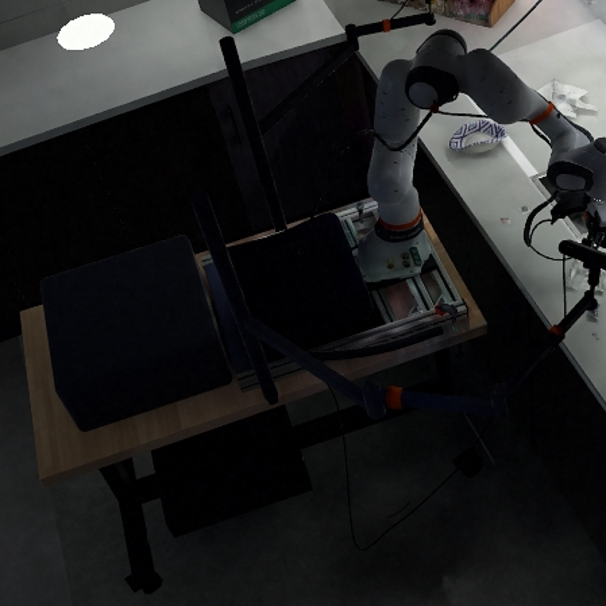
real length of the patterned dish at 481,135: 0.17 m
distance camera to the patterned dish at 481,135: 3.02 m
